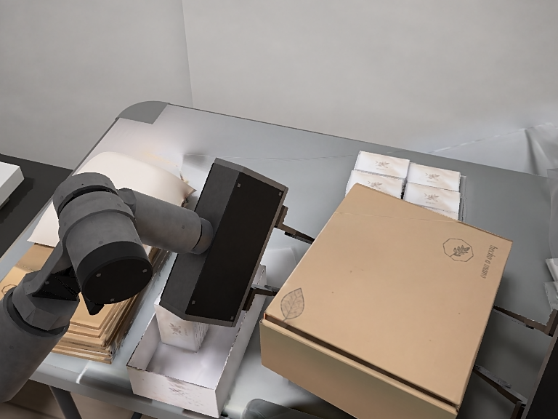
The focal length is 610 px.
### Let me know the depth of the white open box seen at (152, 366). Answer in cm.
81.1 centimetres.

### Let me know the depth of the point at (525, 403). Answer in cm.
58.8 centimetres.

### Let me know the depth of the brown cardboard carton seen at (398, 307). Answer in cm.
64.6 centimetres.

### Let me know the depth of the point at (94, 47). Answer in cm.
125.8 centimetres.

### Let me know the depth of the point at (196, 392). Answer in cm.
73.4 centimetres.

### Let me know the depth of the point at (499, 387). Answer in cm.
62.6 centimetres.

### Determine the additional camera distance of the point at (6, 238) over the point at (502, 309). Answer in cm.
68.8 centimetres.

